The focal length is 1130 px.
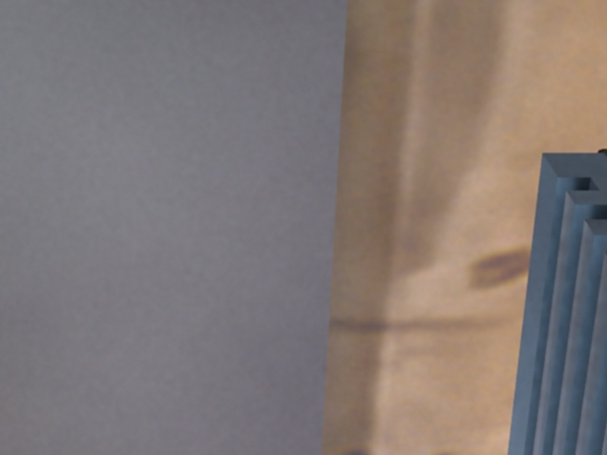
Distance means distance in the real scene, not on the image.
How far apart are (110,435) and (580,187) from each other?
0.10 metres

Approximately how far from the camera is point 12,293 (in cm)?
13.3

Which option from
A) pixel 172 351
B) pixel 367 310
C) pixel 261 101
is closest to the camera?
pixel 261 101

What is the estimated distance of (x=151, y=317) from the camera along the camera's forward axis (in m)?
0.14

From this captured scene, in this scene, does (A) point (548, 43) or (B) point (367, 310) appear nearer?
(A) point (548, 43)

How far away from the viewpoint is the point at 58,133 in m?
0.12

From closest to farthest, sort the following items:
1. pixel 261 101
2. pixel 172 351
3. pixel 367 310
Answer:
1. pixel 261 101
2. pixel 172 351
3. pixel 367 310

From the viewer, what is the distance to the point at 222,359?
14.1 centimetres

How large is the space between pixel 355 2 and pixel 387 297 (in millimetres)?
51

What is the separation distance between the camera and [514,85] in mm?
147

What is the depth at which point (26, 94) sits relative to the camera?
0.12 meters

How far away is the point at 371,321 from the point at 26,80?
0.08 meters

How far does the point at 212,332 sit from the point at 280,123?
1.26 inches

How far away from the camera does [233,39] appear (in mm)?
112

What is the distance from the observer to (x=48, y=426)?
0.487ft

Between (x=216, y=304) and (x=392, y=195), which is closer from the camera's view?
(x=216, y=304)

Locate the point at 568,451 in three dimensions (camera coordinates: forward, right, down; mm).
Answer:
(70, 16, 13)

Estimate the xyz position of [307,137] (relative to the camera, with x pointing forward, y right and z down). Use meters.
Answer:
(0.120, 0.000, -0.009)

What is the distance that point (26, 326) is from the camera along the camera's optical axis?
0.14m

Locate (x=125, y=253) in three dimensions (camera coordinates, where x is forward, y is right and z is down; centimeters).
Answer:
(12.9, -2.0, 0.3)

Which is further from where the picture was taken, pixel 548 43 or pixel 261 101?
pixel 548 43

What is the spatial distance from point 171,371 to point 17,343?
19 millimetres
